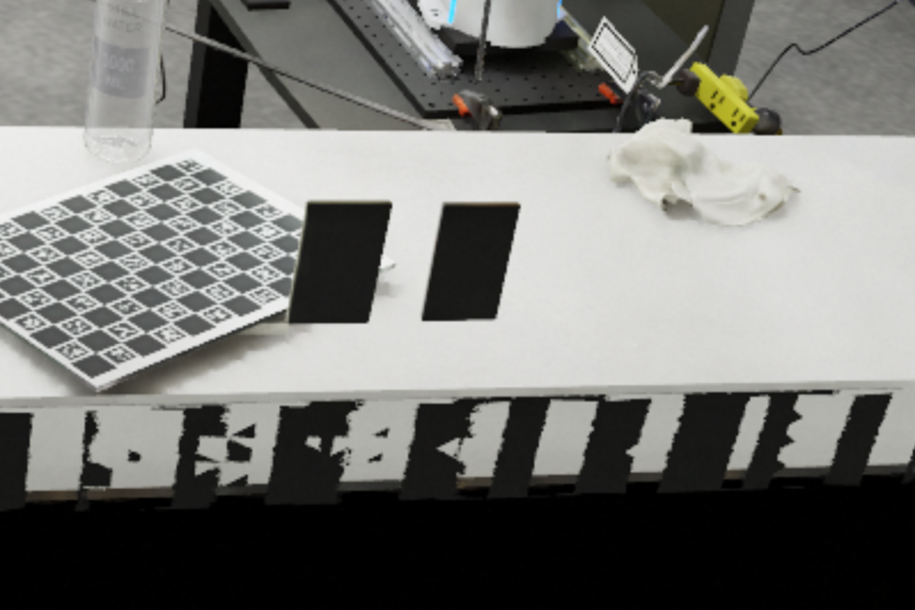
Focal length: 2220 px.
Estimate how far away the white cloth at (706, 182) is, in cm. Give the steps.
Actual span ~ 17.1 cm
Edge pixels: (630, 140), (768, 217)
Apparent span = sqrt((768 - 630)**2 + (217 - 140)**2) = 158 px
Distance = focal length * actual span / apparent span = 2220 * 17.1 / 158 = 240.3 cm
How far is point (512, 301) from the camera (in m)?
2.214
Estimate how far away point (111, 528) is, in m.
1.909
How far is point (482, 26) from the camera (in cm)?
260.1
